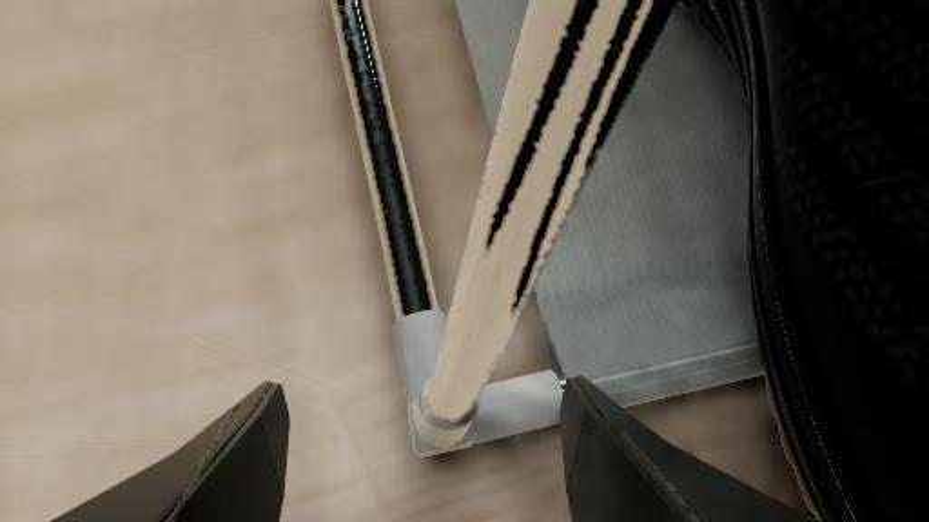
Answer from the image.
Right now, the spot at pixel (724, 26) is 126 mm from the gripper tips.
The spot at pixel (851, 96) lies ahead of the gripper tips, along the gripper axis, by 46 mm.
The lateral correction needed for the spot at pixel (15, 169) is to the left.
The horizontal offset in the image from the tool tip to the spot at pixel (851, 96) is 78 mm to the right.
